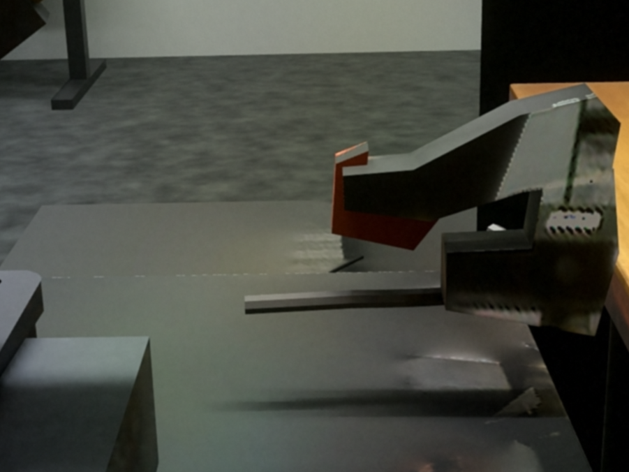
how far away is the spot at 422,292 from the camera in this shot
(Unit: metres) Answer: 0.444
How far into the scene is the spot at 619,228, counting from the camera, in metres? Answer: 0.566
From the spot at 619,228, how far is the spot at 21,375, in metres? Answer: 0.325
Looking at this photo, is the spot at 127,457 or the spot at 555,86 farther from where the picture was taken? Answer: spot at 555,86
